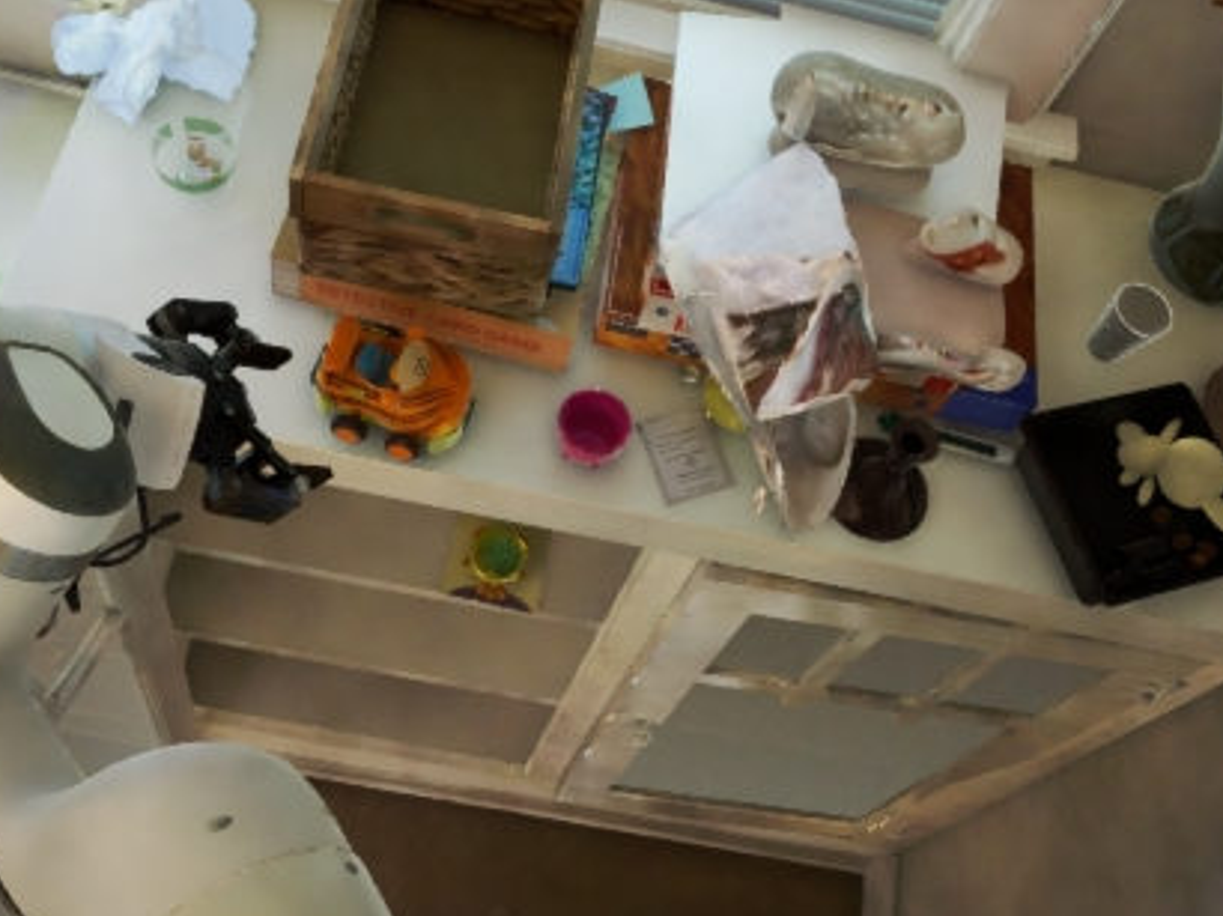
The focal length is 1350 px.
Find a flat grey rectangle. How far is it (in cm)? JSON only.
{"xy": [696, 455], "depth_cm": 110.3}
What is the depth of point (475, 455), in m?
1.070
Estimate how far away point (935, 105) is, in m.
1.027
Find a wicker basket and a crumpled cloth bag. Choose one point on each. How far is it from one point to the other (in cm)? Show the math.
Wicker basket: at (419, 111), depth ≈ 112.4 cm
Crumpled cloth bag: at (759, 314), depth ≈ 97.4 cm
Difference in the image plane ≈ 32.3 cm
Depth difference = 112.4 − 97.4 = 15.0 cm
Distance = √(difference in the image plane² + depth difference²) = √(32.3² + 15.0²) = 35.6 cm
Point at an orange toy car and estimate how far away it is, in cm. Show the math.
Pixel: (344, 374)
Edges: (316, 363), (471, 414)
Size in the image = √((471 − 316)² + (414 − 363)²) = 163 px
Physical size ≈ 12.5 cm
Depth = focal length × physical size ÷ size in the image = 1350 × 12.5 ÷ 163 = 103.5 cm
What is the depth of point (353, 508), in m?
1.448
